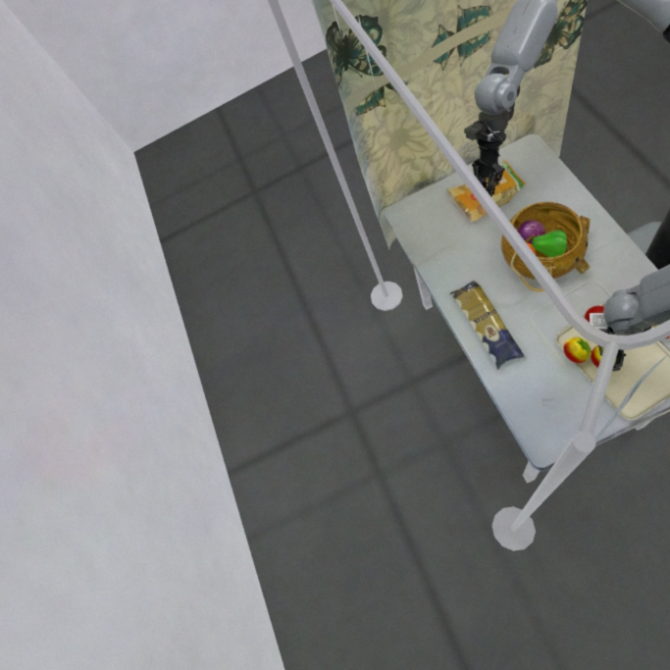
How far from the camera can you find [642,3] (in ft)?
3.670

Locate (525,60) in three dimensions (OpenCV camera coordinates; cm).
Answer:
(46.0, -65.6, 120.4)

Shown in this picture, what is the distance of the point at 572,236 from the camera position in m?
1.572

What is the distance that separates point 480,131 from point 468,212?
43.4 cm

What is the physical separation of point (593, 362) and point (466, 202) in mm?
667

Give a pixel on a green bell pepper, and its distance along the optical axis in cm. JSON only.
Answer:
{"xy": [548, 240], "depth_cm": 153.2}

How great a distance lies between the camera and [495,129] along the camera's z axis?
1.294m

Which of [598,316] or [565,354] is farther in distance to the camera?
[565,354]

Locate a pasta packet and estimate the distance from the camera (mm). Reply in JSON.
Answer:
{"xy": [502, 348], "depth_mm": 1499}

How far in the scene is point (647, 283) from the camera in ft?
3.393

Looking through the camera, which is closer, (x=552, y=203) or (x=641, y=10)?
(x=641, y=10)

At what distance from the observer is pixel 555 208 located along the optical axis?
5.109 feet

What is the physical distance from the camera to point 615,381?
4.600 ft

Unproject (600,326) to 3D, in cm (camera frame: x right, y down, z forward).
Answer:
(62.6, -2.1, 119.1)

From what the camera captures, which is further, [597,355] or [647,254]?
[647,254]

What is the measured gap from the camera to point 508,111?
130.4 cm

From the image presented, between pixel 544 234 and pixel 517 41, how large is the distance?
0.568 meters

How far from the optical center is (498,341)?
1.510 meters

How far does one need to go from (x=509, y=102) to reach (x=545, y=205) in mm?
418
